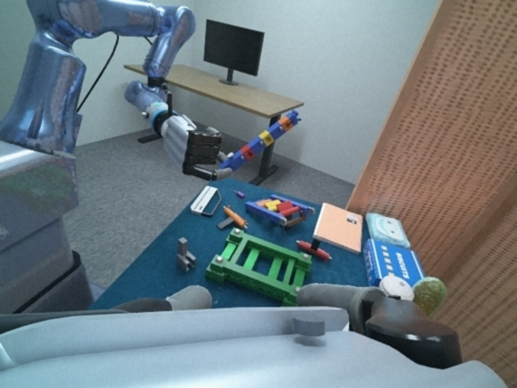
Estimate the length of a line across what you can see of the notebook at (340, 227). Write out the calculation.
Real span ≈ 14.8 cm
Edge pixels: (318, 219), (361, 235)
Span in the image = √((361 - 318)² + (235 - 219)²) = 46 px
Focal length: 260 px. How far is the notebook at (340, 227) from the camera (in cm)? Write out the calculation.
Depth = focal length · real span / span in the image = 260 · 14.8 / 46 = 83.7 cm
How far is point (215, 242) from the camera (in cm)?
73.1
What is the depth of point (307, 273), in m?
0.67
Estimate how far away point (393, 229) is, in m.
0.87
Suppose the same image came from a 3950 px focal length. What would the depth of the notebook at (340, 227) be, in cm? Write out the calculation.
Depth = focal length · real span / span in the image = 3950 · 14.8 / 46 = 1270.9 cm
